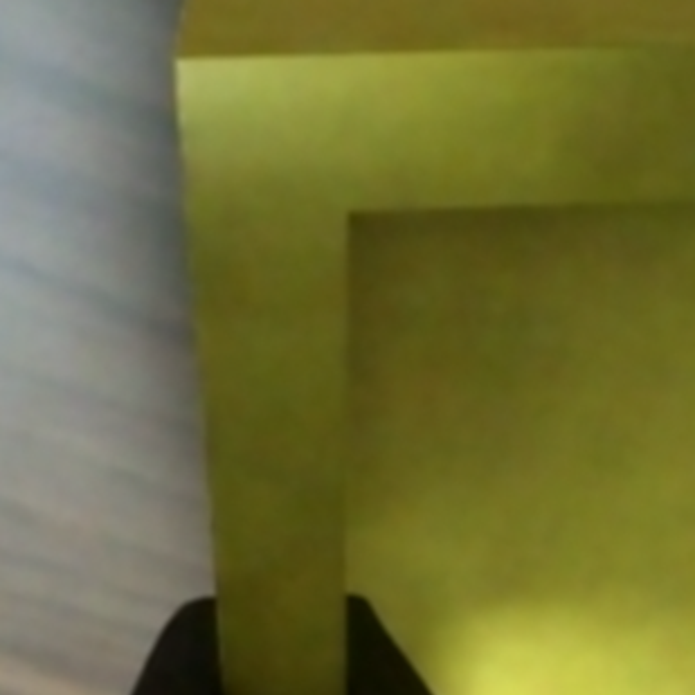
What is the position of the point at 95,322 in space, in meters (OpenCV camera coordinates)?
(-0.024, -0.002, 0.103)

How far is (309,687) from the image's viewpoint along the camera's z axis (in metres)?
0.073

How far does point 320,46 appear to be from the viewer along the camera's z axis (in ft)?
0.169

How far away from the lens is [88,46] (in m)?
0.090

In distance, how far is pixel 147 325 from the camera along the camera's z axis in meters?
0.104

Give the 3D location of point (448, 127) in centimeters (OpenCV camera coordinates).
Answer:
(0.5, -1.1, 5.3)

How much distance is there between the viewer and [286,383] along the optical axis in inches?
2.37

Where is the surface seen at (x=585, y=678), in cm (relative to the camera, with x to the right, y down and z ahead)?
(2.7, 3.7, 12.6)

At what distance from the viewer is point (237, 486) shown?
64 mm

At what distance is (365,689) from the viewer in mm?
78

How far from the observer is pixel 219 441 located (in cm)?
6.2

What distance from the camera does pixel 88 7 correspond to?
0.290ft
